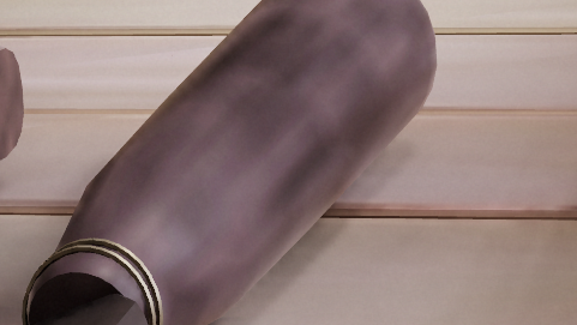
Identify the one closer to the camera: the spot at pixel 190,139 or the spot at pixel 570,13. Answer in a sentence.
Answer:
Between the spot at pixel 190,139 and the spot at pixel 570,13, the one closer to the camera is the spot at pixel 190,139.
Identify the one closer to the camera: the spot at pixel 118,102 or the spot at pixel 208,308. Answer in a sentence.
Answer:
Between the spot at pixel 118,102 and the spot at pixel 208,308, the one closer to the camera is the spot at pixel 208,308.
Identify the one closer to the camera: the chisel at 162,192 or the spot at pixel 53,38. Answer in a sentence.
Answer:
Between the chisel at 162,192 and the spot at pixel 53,38, the one closer to the camera is the chisel at 162,192.
